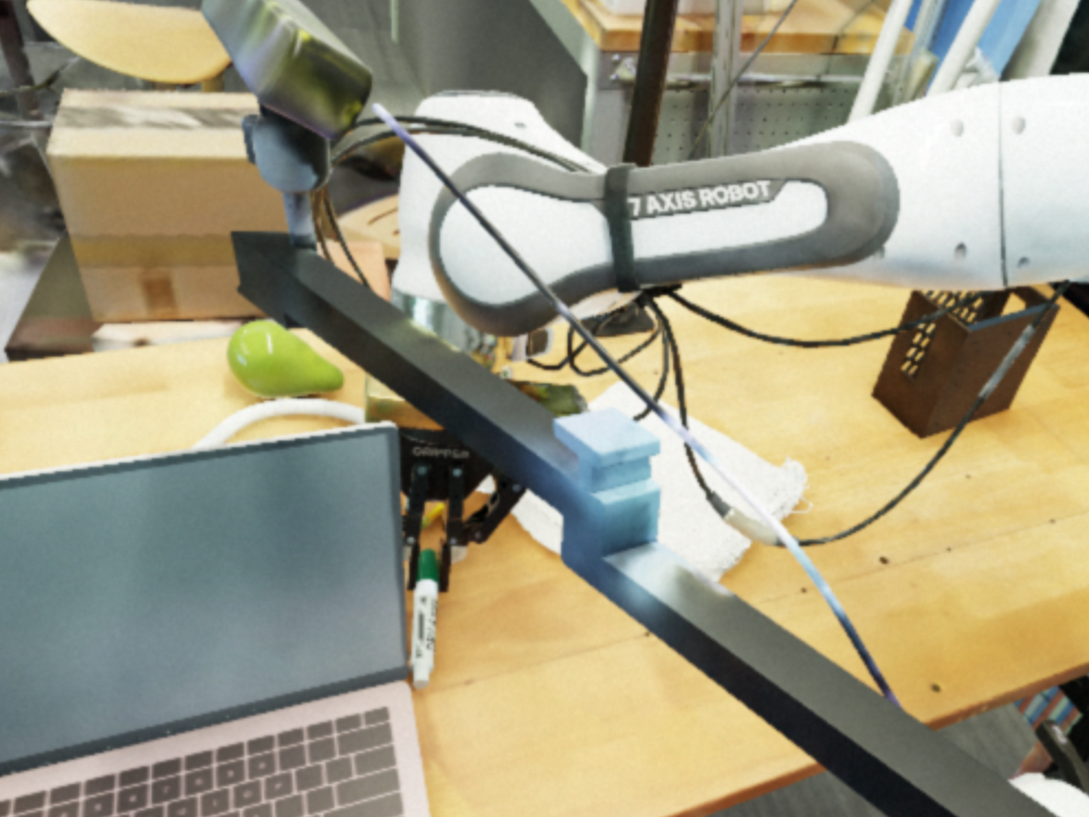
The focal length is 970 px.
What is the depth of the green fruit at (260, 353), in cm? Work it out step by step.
Actual span ≈ 8.2 cm
Edge pixels: (234, 332), (310, 393)
Apparent span = sqrt((310 - 234)^2 + (393 - 332)^2) = 97 px
Depth = focal length * actual span / apparent span = 970 * 8.2 / 97 = 82.0 cm
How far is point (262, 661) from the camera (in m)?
0.619
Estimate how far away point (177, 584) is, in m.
0.564
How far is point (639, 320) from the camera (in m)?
1.063
